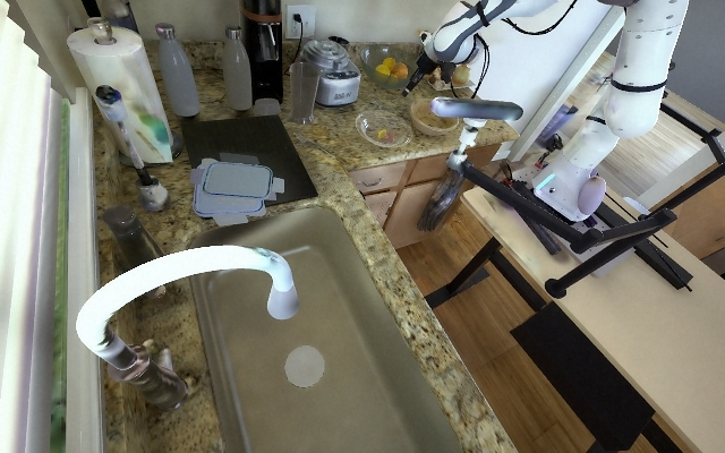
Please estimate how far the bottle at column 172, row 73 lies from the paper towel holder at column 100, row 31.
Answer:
0.221 m.
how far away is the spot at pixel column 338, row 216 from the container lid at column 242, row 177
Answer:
0.296 m.
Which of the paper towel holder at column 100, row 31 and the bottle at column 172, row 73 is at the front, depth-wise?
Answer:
The paper towel holder.
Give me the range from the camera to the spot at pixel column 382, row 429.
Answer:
0.820 m.
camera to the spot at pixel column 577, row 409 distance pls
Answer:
1.080 m.
